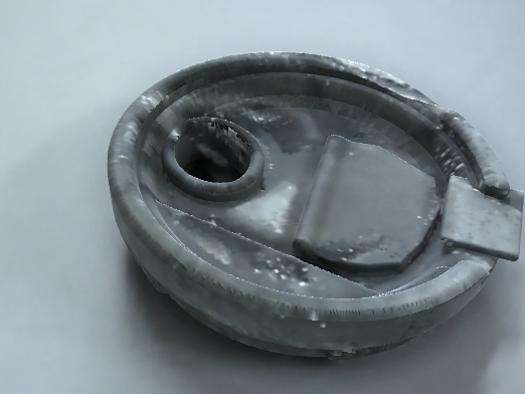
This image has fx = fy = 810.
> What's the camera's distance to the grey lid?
The camera is 18.6 centimeters from the grey lid.
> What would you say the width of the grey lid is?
It measures about 8.7 centimeters.
